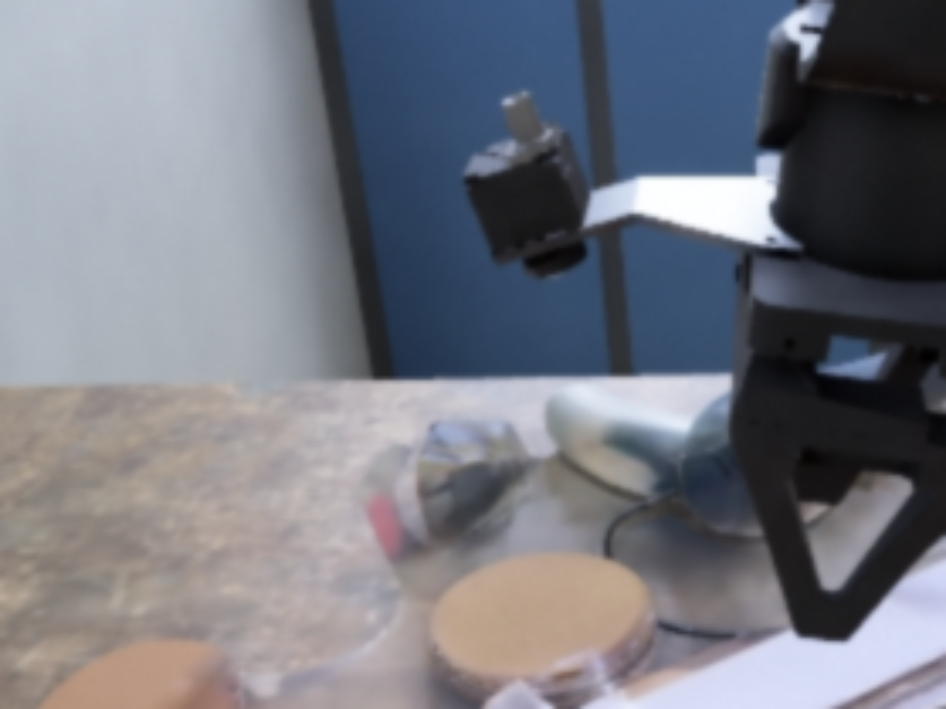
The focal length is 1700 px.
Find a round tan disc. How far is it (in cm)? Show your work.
Position in the image: (483, 639)
Edges: (431, 617), (650, 617)
Span in the image = 650 - 431 = 219 px
True span ≈ 9.4 cm
Distance from the camera = focal length × true span / span in the image = 1700 × 9.4 / 219 = 73.0 cm
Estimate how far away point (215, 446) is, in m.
0.917
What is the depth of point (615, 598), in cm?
73.1
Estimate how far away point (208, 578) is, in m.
0.801
